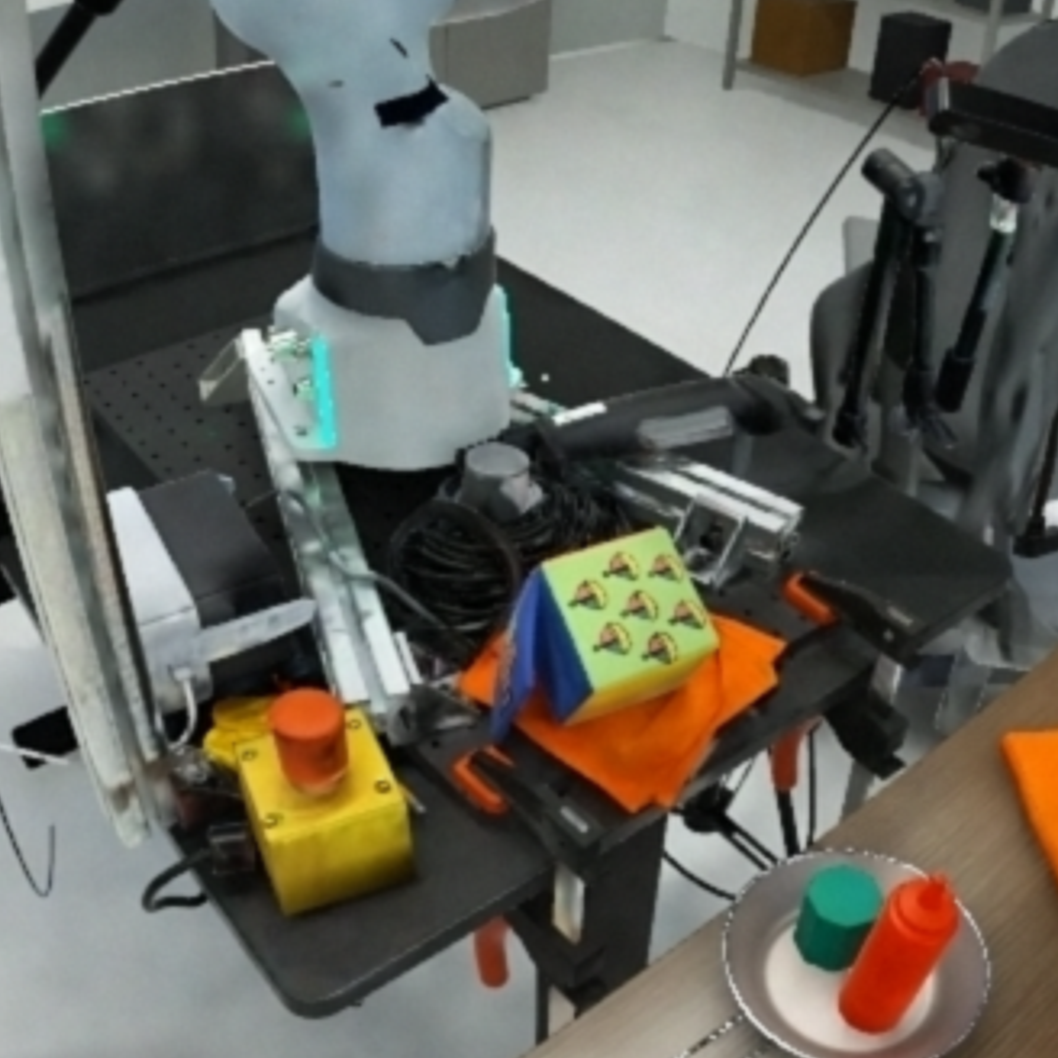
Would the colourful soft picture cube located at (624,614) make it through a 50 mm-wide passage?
No
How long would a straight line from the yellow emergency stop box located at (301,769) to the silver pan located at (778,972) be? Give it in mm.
~257 mm
